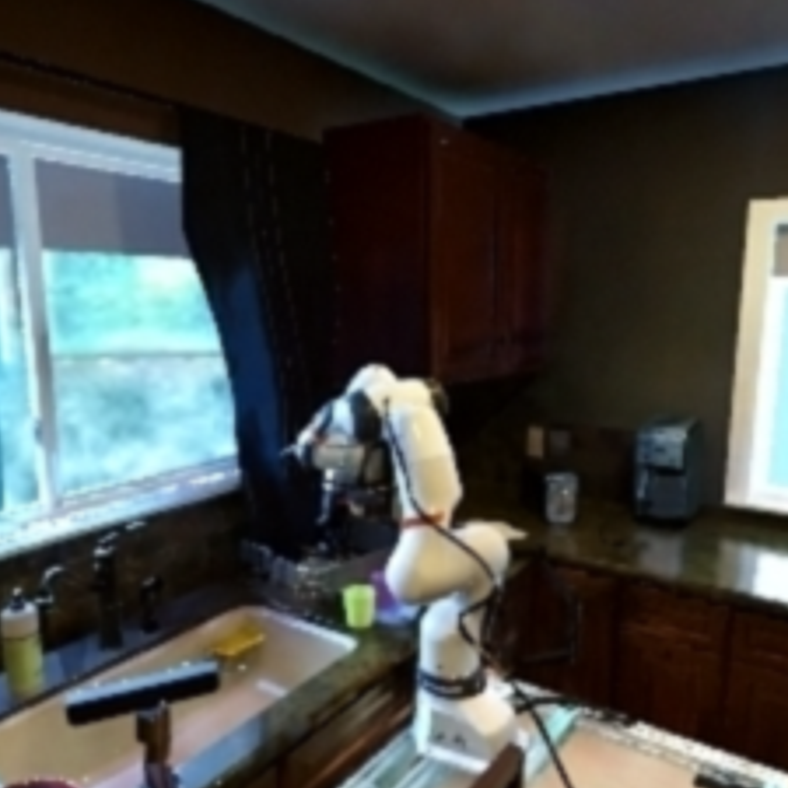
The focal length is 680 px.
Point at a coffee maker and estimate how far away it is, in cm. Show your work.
Pixel: (681, 446)
Opposite edges: (661, 528), (673, 416)
Size in the image = √((673 − 661)² + (528 − 416)²) = 113 px
Actual size ≈ 39.2 cm
Depth = focal length × actual size / size in the image = 680 × 39.2 / 113 = 235.9 cm
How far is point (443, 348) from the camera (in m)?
2.074
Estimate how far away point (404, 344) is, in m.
2.034
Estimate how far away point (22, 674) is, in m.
1.324
